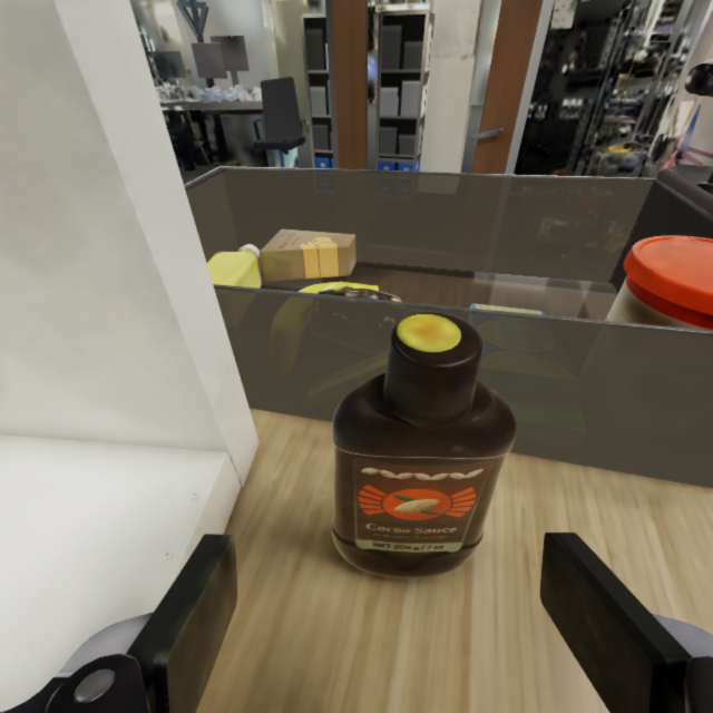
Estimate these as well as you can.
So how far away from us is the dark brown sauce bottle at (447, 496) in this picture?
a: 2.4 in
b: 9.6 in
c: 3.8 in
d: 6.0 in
d
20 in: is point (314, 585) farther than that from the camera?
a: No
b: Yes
a
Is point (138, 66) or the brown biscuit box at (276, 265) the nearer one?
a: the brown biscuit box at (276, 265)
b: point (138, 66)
b
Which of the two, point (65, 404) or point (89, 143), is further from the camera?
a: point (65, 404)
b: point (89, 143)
a
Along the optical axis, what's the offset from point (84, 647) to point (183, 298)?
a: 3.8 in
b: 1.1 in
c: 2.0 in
a
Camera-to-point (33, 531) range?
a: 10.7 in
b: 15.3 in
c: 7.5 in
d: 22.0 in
c
